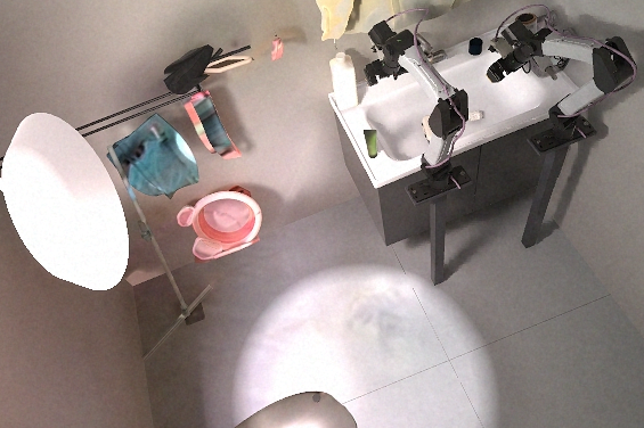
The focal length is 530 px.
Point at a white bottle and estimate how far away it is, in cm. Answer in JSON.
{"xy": [342, 70], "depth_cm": 192.2}
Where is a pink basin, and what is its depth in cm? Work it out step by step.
Position in the image: (209, 219)
Opposite edges: (197, 234), (259, 207)
Span in pixels = sqrt((259 - 197)^2 + (234 - 207)^2) = 68 px
True span: about 30.9 cm
Depth = focal length * true span / span in pixels = 530 * 30.9 / 68 = 240.8 cm
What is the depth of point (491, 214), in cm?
258.4
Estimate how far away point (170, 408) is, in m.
2.366
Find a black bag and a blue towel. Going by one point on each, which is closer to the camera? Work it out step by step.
Black bag: pixel (192, 72), depth: about 175.9 cm
Blue towel: pixel (168, 169), depth: about 202.7 cm
Comparison: 175.9 < 202.7
Answer: black bag
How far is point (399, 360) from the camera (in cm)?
228.7
